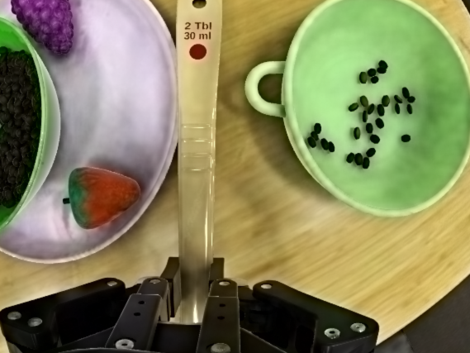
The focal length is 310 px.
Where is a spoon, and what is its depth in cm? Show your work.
Location: (201, 175)
Opposite edges: (177, 153), (215, 153)
Size in the image = 215 - 177 = 38 px
Real size ~ 2.1 cm
Distance from the camera = focal length * real size / size in the image = 310 * 2.1 / 38 = 17.1 cm
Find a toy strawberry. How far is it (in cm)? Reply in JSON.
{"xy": [93, 185], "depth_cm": 18.6}
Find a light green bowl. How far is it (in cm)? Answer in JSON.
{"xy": [396, 39], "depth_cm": 21.2}
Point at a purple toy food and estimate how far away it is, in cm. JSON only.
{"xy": [48, 21], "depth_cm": 19.5}
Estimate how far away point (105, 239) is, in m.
0.205
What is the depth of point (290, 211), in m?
0.224
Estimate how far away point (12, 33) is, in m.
0.172
